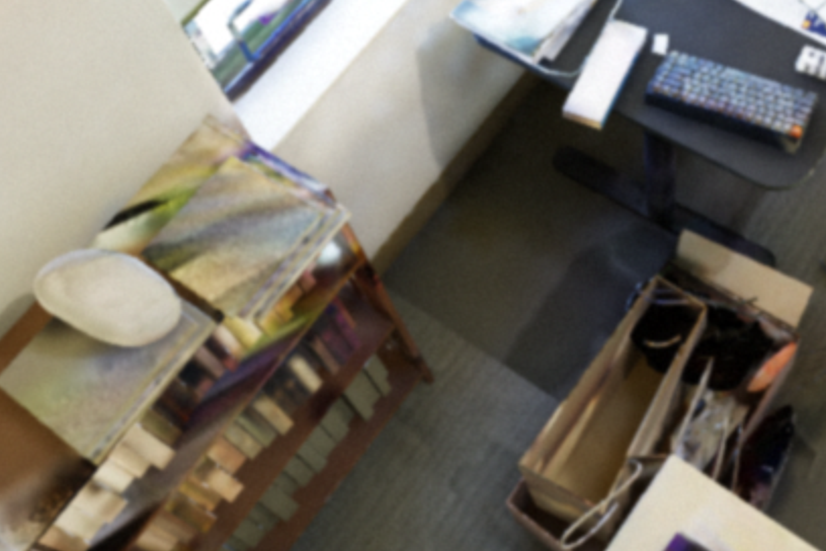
the keyboard @ (733, 110) long side (metres): 0.3
